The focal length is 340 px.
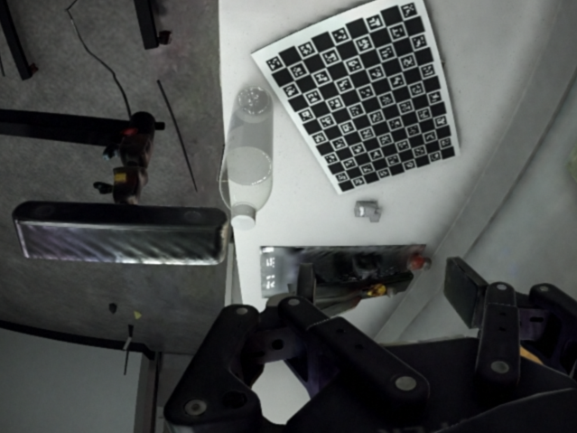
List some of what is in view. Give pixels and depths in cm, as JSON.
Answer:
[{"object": "checkerboard calibration board", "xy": [399, 100], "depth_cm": 57.6}, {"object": "water bottle", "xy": [255, 149], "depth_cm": 44.0}, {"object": "small grey blocks", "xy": [363, 211], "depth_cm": 79.9}]

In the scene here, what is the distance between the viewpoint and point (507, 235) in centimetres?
66.7

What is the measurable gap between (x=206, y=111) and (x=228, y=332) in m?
1.60

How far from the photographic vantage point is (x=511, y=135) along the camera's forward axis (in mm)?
625

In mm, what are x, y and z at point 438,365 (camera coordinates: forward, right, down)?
(81, 41, 42)

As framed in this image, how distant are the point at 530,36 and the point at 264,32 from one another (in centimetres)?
50.7

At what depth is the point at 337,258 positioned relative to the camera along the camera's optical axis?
0.99 metres

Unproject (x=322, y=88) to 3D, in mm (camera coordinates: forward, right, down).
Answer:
(565, 59, -226)

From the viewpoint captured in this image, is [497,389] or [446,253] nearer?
[497,389]

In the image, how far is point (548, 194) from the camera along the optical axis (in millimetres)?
532

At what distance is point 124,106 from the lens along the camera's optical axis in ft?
4.90

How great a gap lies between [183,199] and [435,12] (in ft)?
5.93

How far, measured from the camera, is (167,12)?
1165 mm

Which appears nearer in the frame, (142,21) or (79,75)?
(142,21)

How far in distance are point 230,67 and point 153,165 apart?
1.42 m

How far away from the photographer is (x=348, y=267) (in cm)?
102.9

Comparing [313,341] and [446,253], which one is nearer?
[313,341]

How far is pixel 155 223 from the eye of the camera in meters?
0.23
